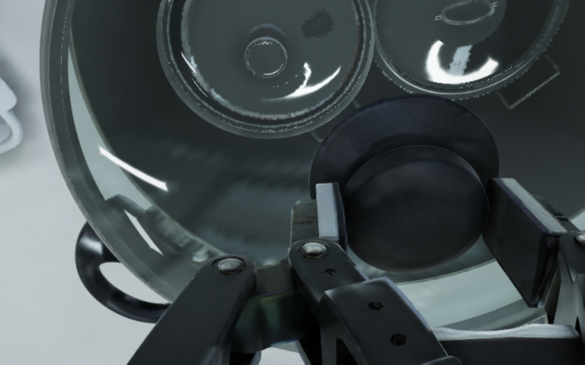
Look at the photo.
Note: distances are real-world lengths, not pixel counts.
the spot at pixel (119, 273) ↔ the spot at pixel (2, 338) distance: 5.9 inches
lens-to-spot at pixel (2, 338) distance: 19.5 inches
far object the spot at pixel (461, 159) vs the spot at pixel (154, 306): the spot at pixel (154, 306)
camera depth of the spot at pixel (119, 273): 17.4 inches
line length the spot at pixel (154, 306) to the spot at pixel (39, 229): 6.4 inches
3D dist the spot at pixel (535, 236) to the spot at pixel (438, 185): 1.1 inches
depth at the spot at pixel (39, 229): 16.2 inches
